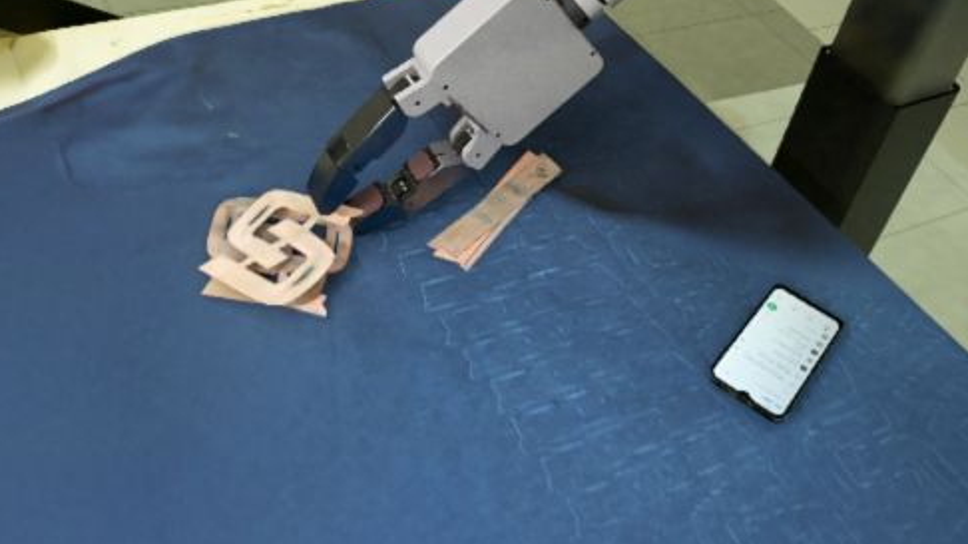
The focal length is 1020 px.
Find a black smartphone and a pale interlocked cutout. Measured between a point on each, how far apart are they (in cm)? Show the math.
Black smartphone: at (791, 327), depth ~ 98.0 cm
Pale interlocked cutout: at (226, 264), depth ~ 92.5 cm
Difference in the image plane ~ 53.0 cm
Depth difference = 98.0 - 92.5 = 5.5 cm
Total distance = sqrt(difference in the image plane**2 + depth difference**2) = sqrt(53.0**2 + 5.5**2) = 53.3 cm
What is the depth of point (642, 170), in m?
1.140
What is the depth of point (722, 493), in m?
0.838
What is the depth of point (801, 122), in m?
1.407
